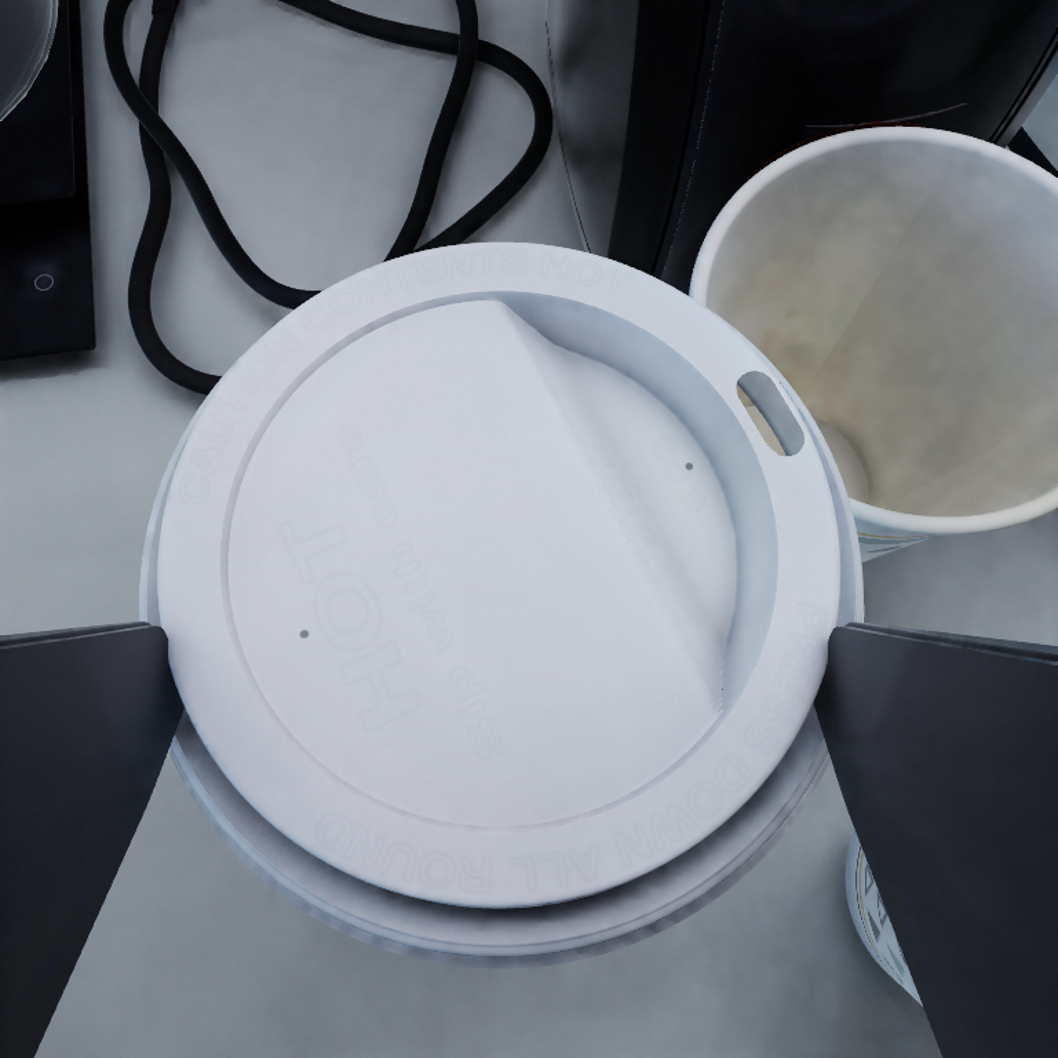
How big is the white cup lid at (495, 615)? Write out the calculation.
Real size ≈ 8.2 cm
Edge pixels: (414, 958), (582, 252)
Apparent size = √((582 − 414)² + (958 − 252)²) = 726 px
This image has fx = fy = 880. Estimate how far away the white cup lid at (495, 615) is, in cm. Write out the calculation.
Depth = focal length × real size / apparent size = 880 × 8.2 / 726 = 9.9 cm
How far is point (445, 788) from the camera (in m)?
0.091
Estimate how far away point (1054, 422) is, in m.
0.189
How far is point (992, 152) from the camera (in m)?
0.181
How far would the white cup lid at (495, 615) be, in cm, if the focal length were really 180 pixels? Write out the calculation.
Depth = focal length × real size / apparent size = 180 × 8.2 / 726 = 2.0 cm
